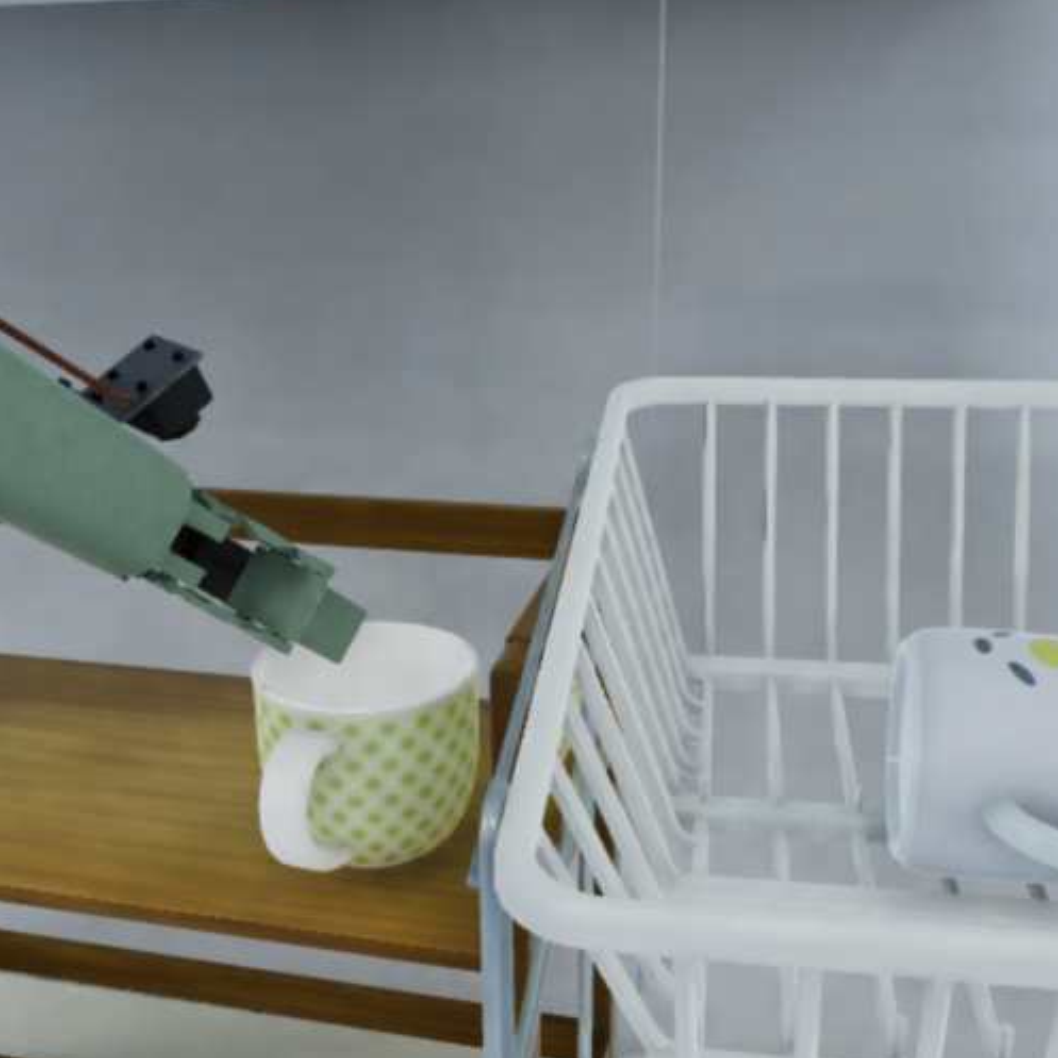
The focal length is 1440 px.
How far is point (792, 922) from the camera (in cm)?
24.2
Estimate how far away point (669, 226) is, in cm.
67.3
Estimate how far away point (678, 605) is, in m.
0.736
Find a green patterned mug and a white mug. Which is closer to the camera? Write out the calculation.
Green patterned mug: pixel (356, 799), depth ≈ 50.7 cm
White mug: pixel (1035, 767), depth ≈ 33.8 cm
Compare the depths: 33.8 < 50.7
Answer: white mug
